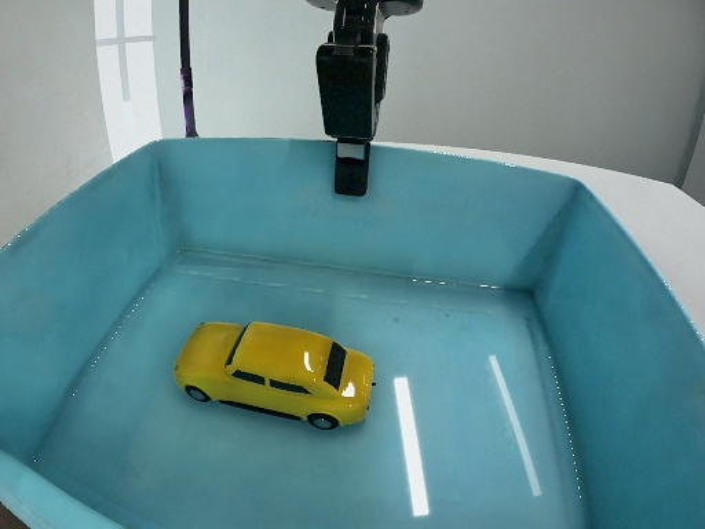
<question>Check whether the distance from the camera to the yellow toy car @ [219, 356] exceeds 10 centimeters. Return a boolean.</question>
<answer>True</answer>
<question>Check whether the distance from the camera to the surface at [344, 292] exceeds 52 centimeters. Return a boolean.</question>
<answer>False</answer>
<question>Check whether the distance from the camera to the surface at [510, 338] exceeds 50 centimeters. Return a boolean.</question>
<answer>False</answer>
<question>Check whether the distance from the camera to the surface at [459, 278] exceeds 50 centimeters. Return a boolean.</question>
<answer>False</answer>
